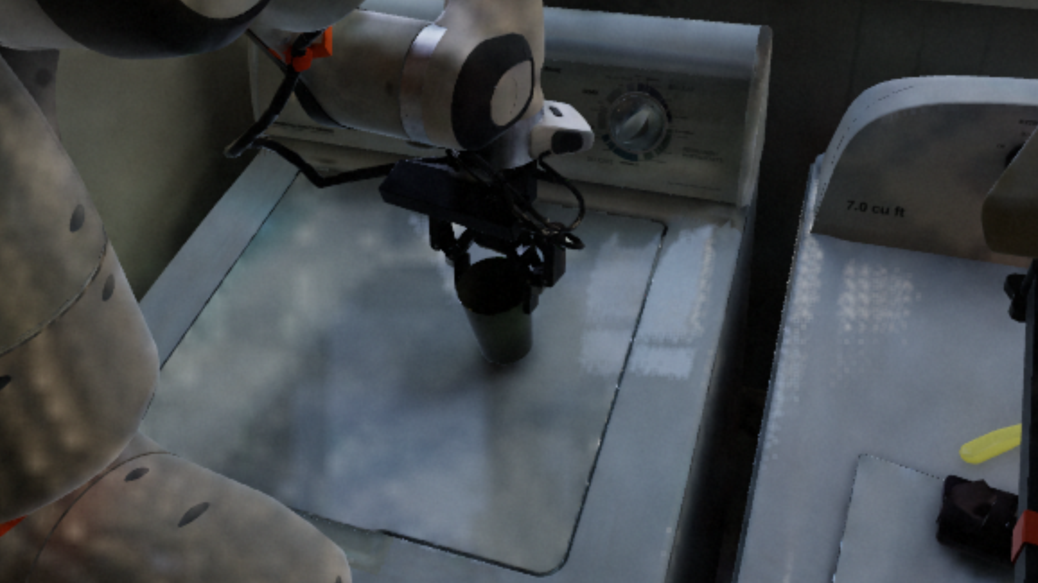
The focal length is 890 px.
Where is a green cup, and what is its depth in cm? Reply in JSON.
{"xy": [476, 293], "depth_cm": 93.5}
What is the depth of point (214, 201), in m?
1.28
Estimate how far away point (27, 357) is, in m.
0.31
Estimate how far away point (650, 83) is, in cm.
104.1
